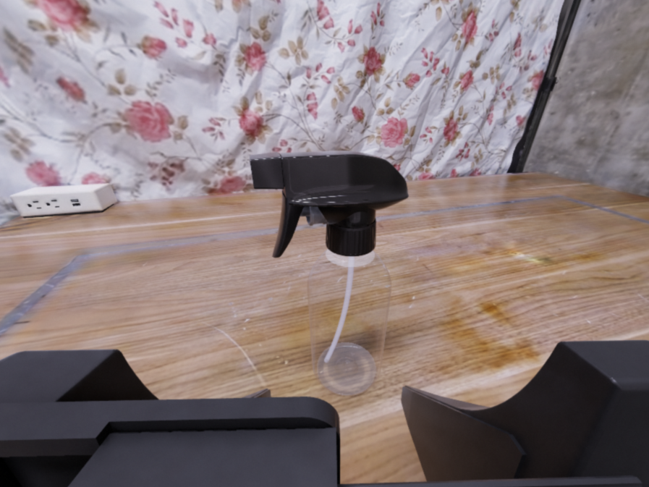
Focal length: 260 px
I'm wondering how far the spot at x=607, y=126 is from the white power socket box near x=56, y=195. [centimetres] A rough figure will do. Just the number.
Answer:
141
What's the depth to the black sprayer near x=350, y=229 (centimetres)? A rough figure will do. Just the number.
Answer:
15
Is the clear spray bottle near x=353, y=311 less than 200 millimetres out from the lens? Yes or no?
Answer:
yes
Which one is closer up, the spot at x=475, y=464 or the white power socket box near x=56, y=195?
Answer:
spot at x=475, y=464
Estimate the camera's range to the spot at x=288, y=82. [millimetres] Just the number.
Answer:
608
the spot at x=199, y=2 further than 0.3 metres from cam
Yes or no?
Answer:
yes
